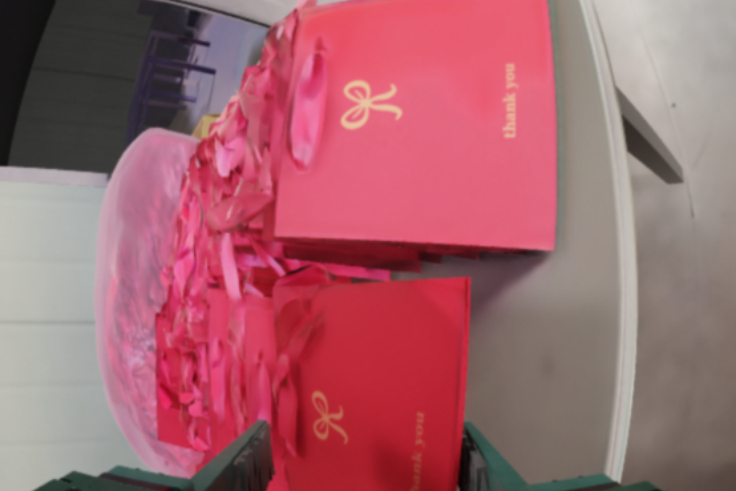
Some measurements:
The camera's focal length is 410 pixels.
From the fingertips, the distance to the gift bag seen at (391, 163) comes to 13.2 cm.
